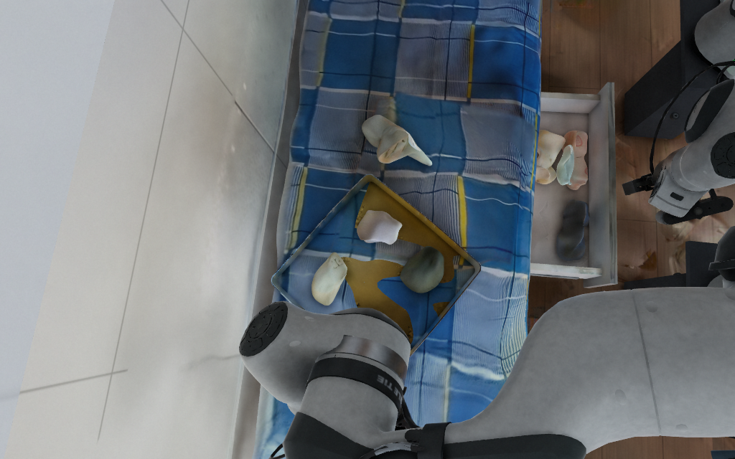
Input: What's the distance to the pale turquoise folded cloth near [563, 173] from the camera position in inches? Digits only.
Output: 42.0
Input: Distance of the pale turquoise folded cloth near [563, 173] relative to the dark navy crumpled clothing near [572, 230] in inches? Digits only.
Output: 5.7
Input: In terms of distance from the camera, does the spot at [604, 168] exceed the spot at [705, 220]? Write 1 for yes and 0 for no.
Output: 0
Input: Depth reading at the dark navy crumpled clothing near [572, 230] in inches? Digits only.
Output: 41.1
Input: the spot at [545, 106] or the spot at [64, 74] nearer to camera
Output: spot at [64, 74]
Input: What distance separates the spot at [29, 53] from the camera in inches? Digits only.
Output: 12.5
